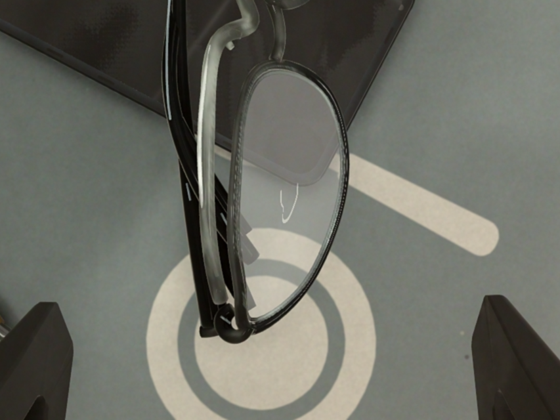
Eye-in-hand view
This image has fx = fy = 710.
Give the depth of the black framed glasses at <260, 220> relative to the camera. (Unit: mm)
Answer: 157
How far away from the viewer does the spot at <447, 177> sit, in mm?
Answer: 227
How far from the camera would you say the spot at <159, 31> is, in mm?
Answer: 220
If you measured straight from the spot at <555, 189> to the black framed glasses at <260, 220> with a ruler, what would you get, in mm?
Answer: 117
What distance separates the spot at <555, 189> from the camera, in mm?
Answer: 226
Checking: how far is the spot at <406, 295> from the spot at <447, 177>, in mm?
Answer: 40
